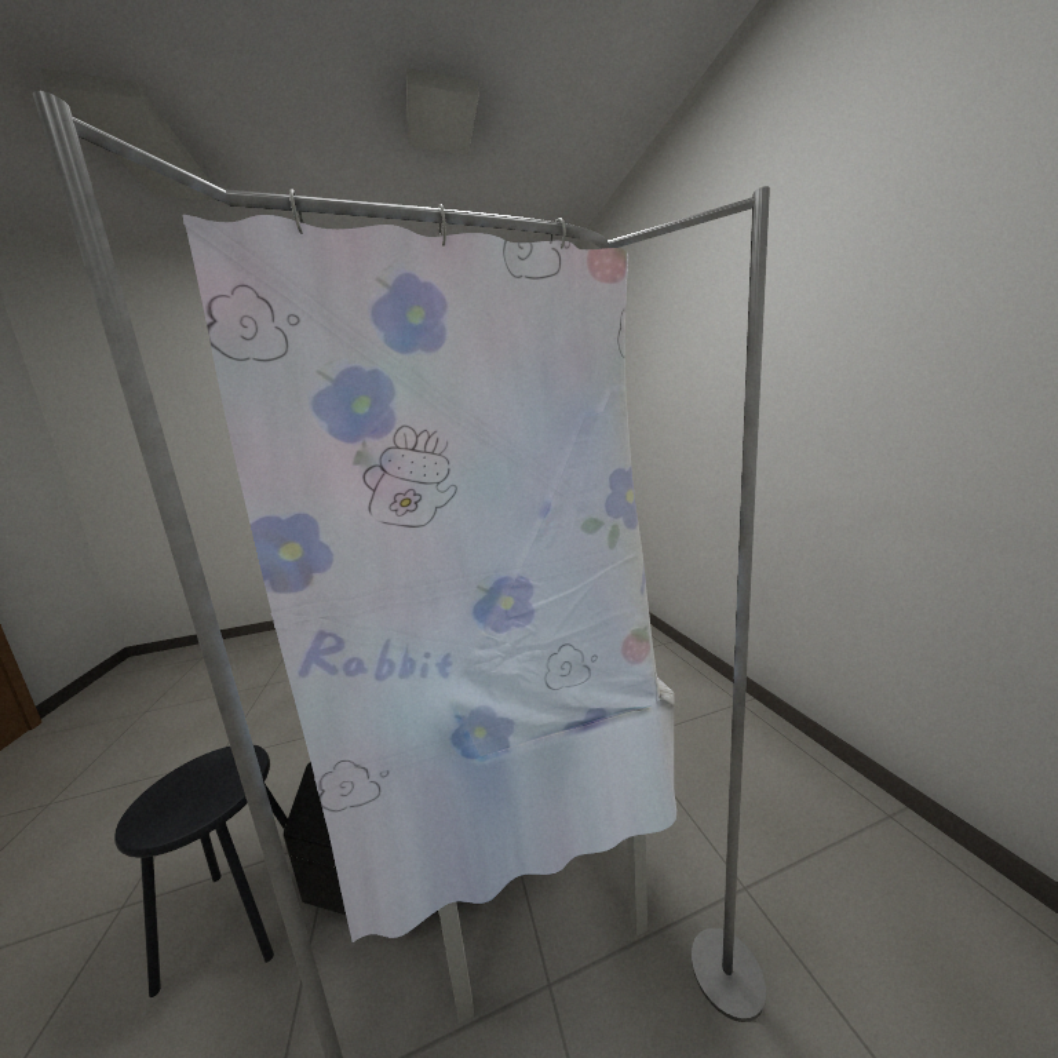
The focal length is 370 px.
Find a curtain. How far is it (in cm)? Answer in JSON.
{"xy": [492, 405], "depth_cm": 59.9}
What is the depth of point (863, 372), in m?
1.214
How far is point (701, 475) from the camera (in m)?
1.966
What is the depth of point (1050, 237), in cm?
83.7
